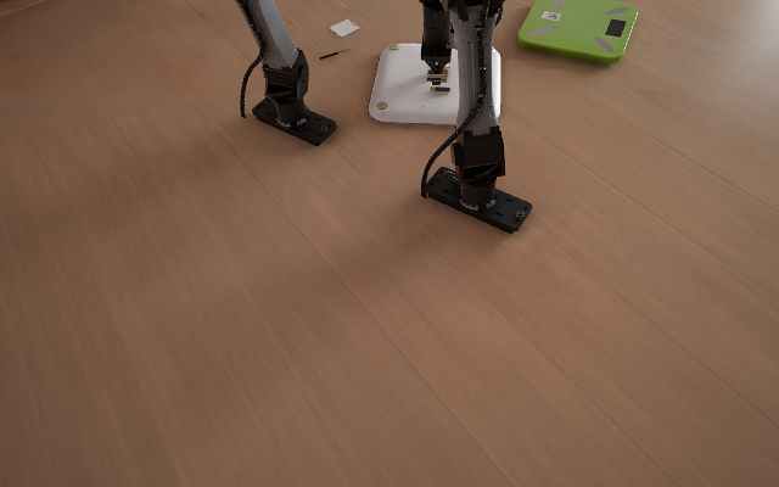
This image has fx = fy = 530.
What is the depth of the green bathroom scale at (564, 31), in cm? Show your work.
Physical span: about 25.2 cm
Opposite edges: (528, 15), (630, 36)
Span in pixels = sqrt((630 - 528)^2 + (36 - 15)^2) = 104 px
Distance = focal length * physical span / span in pixels = 530 * 25.2 / 104 = 128.4 cm
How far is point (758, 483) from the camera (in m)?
0.709
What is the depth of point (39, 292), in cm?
96.8
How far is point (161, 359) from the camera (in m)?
0.872
